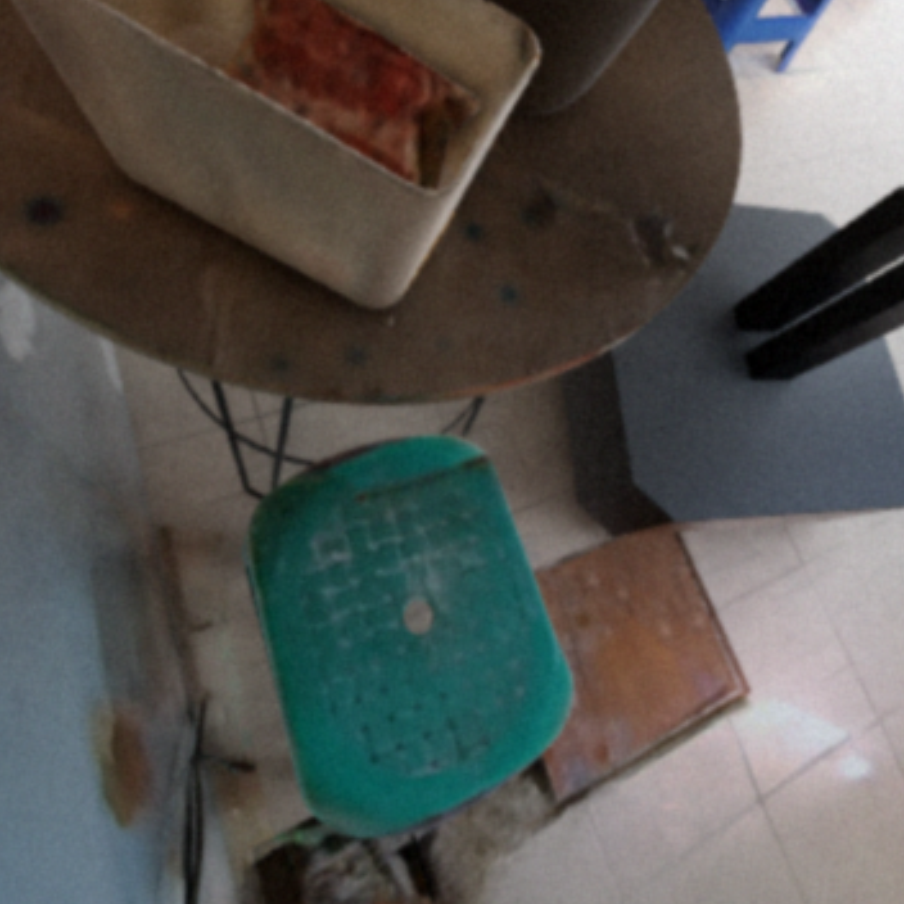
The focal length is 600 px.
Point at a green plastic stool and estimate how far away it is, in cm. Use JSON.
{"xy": [337, 527], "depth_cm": 56.4}
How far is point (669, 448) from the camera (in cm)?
95.8
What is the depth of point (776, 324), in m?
1.072
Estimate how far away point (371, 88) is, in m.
0.313
